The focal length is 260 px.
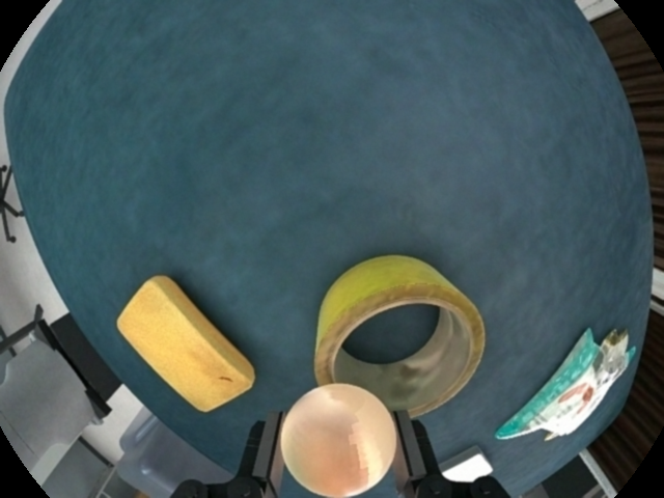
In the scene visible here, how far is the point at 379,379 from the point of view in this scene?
17.4 centimetres

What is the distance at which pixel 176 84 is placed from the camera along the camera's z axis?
0.458ft

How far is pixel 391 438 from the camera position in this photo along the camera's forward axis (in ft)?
0.26

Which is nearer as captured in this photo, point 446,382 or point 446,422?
point 446,382

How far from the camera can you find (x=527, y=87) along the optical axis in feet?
0.45

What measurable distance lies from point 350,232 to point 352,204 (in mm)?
18

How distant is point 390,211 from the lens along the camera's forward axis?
164 millimetres

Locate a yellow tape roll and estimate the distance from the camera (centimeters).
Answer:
[363,286], 13.4 centimeters

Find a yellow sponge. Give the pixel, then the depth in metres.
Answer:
(164,315), 0.152 metres

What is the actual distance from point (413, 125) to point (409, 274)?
9.6cm

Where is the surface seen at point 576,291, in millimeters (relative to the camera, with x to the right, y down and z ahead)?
(251, 43, 180)

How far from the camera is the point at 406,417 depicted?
93 mm

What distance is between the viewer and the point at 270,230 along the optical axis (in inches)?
6.57

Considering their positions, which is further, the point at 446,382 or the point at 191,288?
the point at 191,288

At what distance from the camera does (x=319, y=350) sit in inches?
5.06

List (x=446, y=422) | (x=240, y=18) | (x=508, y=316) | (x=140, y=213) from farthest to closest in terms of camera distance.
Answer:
(x=446, y=422)
(x=508, y=316)
(x=140, y=213)
(x=240, y=18)

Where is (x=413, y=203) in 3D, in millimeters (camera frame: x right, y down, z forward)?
(53, -30, 162)

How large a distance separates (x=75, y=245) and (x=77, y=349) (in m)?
0.20

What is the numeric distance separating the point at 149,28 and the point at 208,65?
0.09 meters
